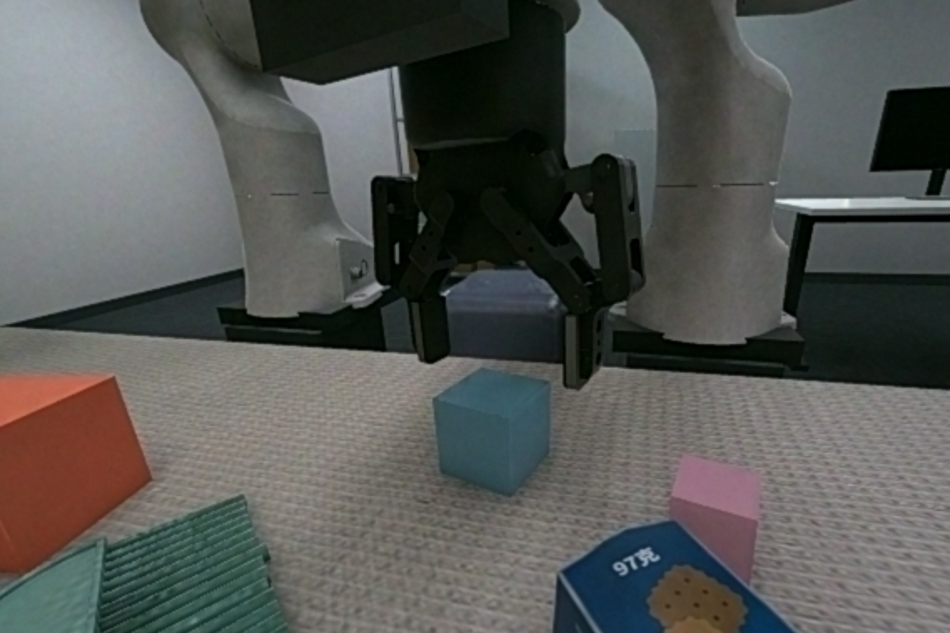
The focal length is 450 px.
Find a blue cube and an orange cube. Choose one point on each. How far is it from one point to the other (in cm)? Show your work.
Blue cube: at (498, 451), depth ≈ 24.2 cm
Orange cube: at (29, 488), depth ≈ 20.7 cm
Gap in the image plane ≈ 21.6 cm
Depth gap = 24.2 - 20.7 = 3.5 cm
Distance = √(gap in the image plane² + depth gap²) = √(21.6² + 3.5²) = 21.9 cm
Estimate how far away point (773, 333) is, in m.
0.427
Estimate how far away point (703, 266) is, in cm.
40.8
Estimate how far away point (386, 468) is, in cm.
27.6
